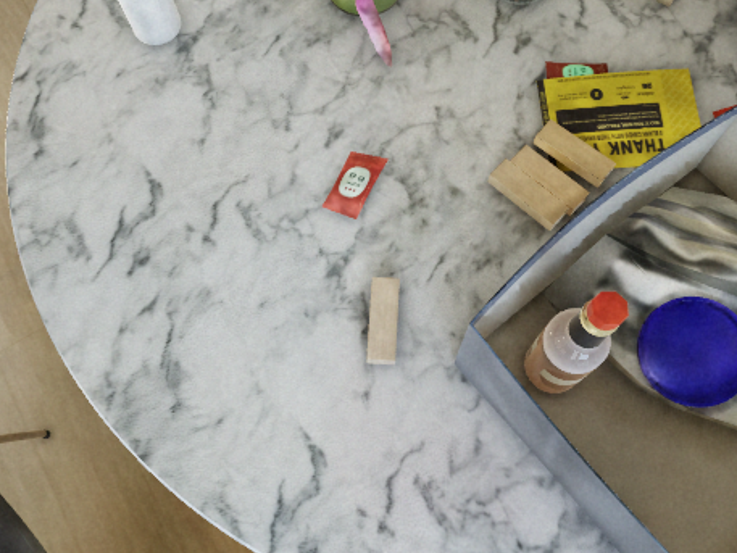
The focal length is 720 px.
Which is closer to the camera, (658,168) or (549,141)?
(658,168)

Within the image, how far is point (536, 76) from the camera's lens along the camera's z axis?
2.391ft

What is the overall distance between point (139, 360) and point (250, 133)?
24.6 centimetres

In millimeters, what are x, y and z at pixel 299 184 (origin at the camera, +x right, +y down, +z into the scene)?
(-67, -89, 692)

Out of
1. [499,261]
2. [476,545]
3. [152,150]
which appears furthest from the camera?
[152,150]

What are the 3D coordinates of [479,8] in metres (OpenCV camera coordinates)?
(0.118, -0.286, 0.759)

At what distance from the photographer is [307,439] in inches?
24.05

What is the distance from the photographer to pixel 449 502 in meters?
0.592

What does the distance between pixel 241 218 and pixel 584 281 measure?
0.317 meters

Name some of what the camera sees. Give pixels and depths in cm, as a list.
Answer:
- small white bottle [147, 26]: 72.0 cm
- wooden block [386, 355]: 61.9 cm
- crumpled silver sheet [676, 255]: 57.5 cm
- blue lid [694, 361]: 57.0 cm

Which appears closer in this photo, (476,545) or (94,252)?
(476,545)

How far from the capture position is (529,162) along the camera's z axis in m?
0.679

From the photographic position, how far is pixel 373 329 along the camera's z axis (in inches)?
24.67

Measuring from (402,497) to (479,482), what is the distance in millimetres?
65

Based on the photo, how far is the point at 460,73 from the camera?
732mm

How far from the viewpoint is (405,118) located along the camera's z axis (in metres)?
0.715

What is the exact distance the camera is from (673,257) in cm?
57.6

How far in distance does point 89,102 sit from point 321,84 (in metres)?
0.239
